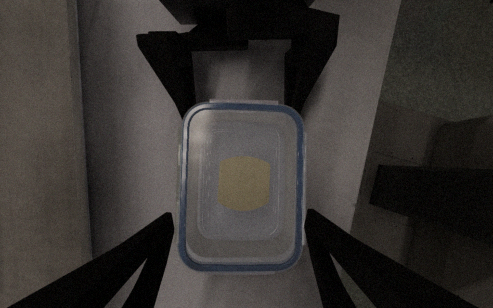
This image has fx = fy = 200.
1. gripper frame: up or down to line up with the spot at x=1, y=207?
down
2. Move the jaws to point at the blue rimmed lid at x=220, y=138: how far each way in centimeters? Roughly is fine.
1 centimeter left / 3 centimeters up
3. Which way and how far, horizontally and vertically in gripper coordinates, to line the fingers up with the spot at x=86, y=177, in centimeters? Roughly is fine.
14 centimeters left; 2 centimeters down
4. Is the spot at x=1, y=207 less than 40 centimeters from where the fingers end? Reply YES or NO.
YES
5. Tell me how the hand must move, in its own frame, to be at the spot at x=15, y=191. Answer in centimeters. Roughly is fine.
19 centimeters left; 2 centimeters down; 5 centimeters forward
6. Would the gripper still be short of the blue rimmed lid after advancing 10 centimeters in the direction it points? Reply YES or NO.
NO
